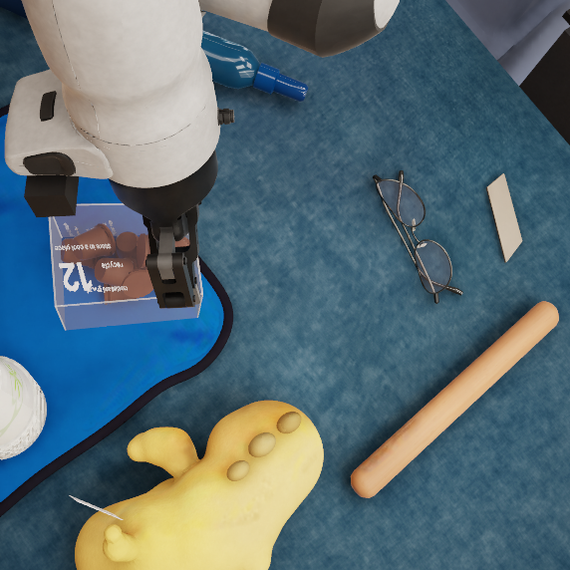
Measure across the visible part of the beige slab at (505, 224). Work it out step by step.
Physical span ~ 7.9 cm
Opposite edges: (495, 179), (513, 253)
Span in pixels = sqrt((513 - 495)**2 + (253 - 179)**2) = 76 px
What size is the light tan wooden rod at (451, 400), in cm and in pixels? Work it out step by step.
Physical span ~ 25.7 cm
Opposite edges: (354, 491), (554, 305)
Span in pixels = sqrt((554 - 354)**2 + (491 - 305)**2) = 273 px
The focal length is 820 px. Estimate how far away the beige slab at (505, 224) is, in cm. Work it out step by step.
Depth = focal length * physical span / span in pixels = 820 * 7.9 / 76 = 85.2 cm
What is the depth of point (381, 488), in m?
0.699
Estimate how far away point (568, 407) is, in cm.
77.3
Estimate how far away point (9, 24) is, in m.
0.793
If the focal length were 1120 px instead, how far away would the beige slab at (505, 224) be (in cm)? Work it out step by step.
Depth = focal length * physical span / span in pixels = 1120 * 7.9 / 76 = 116.4 cm
